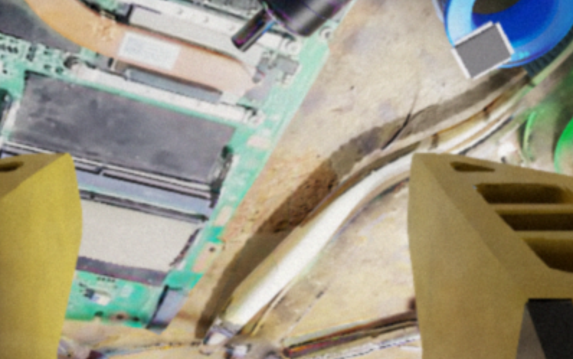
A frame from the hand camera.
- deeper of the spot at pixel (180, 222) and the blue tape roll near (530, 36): The spot at pixel (180, 222)
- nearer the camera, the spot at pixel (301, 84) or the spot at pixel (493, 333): The spot at pixel (493, 333)
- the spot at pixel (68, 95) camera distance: 278 mm
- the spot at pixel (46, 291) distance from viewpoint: 127 mm
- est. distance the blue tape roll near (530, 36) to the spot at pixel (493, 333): 199 mm
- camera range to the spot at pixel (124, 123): 288 mm
